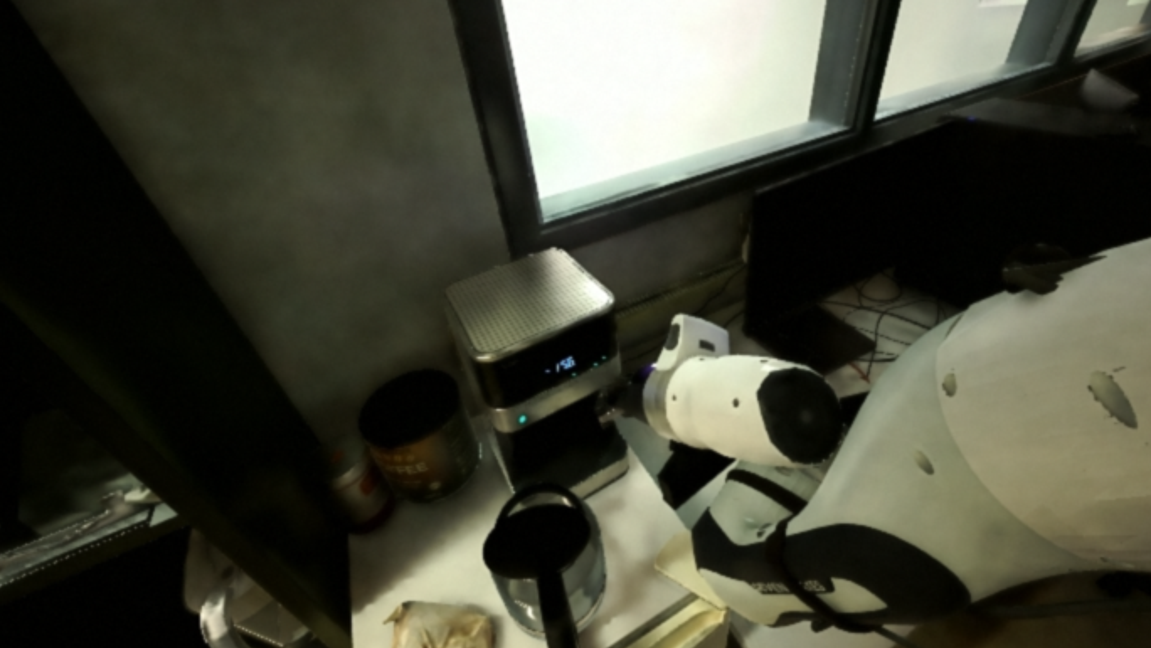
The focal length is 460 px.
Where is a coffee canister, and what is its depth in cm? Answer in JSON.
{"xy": [431, 462], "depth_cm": 73.8}
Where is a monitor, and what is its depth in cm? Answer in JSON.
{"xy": [838, 207], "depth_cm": 92.1}
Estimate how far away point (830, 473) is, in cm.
25.9
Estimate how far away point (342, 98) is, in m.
0.625
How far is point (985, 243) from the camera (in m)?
1.141
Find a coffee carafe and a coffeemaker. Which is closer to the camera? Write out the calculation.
Coffee carafe: pixel (557, 547), depth: about 49.9 cm
Coffeemaker: pixel (534, 387), depth: about 59.2 cm
Comparison: 49.9 < 59.2
Closer to the camera: coffee carafe
